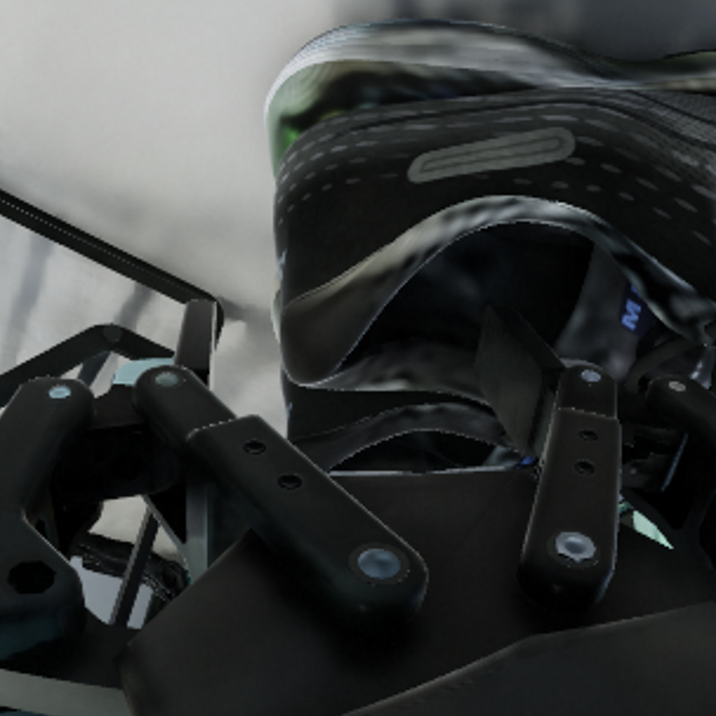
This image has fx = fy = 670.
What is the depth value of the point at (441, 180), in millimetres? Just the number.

171

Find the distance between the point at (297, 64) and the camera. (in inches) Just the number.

8.1

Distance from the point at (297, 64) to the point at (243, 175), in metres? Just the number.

0.070

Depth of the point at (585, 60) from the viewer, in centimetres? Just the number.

20.0

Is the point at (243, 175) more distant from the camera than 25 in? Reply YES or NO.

NO

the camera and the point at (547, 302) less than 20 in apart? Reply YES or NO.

YES

